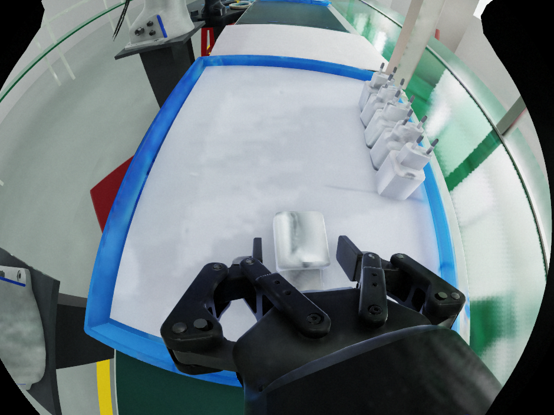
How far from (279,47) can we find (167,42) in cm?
30.9

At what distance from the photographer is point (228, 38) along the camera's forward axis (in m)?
0.385

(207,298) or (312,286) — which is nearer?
(207,298)

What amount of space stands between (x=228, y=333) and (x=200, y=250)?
0.074m

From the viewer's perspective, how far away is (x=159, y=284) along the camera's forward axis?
0.519ft

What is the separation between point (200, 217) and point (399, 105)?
0.234 m

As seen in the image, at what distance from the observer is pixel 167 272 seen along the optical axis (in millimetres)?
163

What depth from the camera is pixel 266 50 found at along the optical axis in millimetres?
352

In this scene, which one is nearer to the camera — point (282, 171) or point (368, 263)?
point (368, 263)

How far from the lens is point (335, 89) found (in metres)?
0.290

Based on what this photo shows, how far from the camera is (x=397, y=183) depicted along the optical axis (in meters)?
0.181

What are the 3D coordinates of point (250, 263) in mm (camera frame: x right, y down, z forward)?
(-15, 31, 115)

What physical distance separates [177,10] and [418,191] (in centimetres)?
67.2

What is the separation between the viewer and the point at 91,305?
0.125 m

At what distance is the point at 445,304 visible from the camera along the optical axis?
7.0cm

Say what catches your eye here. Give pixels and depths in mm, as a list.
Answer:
- blue tray (110,249): 157 mm
- white charger (409,163): 167 mm

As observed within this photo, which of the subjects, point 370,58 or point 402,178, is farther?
point 370,58

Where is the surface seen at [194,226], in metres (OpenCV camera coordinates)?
(-0.074, 0.018, 0.184)
